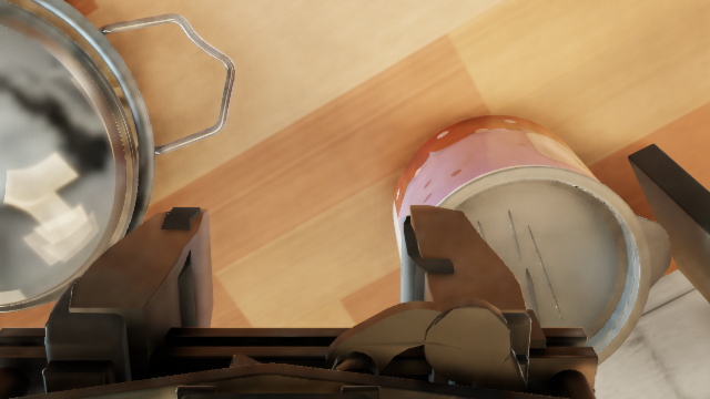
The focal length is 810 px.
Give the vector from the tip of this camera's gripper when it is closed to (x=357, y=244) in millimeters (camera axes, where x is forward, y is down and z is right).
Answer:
(91, 1, 11)

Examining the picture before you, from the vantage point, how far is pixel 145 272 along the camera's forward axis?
0.441 ft

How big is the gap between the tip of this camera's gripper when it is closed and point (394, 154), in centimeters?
8.8

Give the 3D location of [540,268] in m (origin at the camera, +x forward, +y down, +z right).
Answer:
(0.215, 0.018, 0.049)

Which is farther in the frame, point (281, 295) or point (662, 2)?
point (281, 295)

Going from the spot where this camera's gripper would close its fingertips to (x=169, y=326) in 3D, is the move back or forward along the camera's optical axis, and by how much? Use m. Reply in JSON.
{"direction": "back", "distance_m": 0.038}

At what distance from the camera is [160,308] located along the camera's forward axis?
13.1cm

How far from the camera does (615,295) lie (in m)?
0.22

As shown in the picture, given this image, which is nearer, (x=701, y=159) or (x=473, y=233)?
(x=473, y=233)

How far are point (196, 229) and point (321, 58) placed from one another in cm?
10.4

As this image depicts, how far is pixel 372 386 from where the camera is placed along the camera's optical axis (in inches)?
4.26

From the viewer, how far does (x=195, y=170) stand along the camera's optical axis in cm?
25.5

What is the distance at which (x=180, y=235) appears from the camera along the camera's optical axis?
0.15 metres

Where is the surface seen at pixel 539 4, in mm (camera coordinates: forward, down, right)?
(239, -57, 54)

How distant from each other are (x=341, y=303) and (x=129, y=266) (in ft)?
0.46

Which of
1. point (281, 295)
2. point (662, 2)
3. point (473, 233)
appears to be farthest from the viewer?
point (281, 295)

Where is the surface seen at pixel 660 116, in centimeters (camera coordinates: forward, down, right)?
(25.1, -2.6, 9.5)

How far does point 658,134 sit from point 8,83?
0.19 meters

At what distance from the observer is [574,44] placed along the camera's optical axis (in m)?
0.24

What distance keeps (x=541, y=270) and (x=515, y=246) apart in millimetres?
10

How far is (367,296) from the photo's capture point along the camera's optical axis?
0.27 meters

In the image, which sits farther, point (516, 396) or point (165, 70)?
point (165, 70)

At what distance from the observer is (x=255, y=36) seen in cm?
24.0

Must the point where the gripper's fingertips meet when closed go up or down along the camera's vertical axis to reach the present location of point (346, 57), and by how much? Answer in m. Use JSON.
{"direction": "up", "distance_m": 0.056}

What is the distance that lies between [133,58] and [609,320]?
15.6 cm

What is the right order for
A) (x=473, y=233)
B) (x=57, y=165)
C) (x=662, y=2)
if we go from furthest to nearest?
(x=662, y=2), (x=57, y=165), (x=473, y=233)
